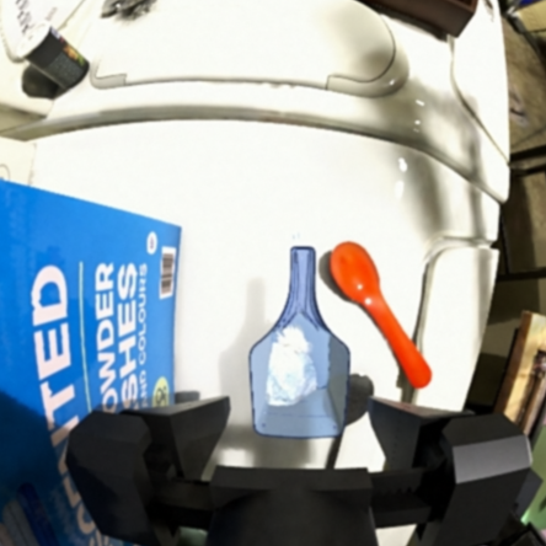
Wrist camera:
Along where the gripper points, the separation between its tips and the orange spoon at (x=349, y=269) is 3.3 inches.
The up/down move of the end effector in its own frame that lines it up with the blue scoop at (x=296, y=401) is 1.1 inches down.
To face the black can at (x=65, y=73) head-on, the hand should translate 9.8 inches left and 11.9 inches up.
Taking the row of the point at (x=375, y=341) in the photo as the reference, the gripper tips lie below it.
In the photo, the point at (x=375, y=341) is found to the right of the gripper.
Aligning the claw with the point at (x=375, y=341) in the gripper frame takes 2.6 inches right and 0.5 inches up.
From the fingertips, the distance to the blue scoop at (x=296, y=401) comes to 2.5 inches.
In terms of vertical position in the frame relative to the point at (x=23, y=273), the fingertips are further down.
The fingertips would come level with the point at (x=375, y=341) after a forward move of 3.3 inches.
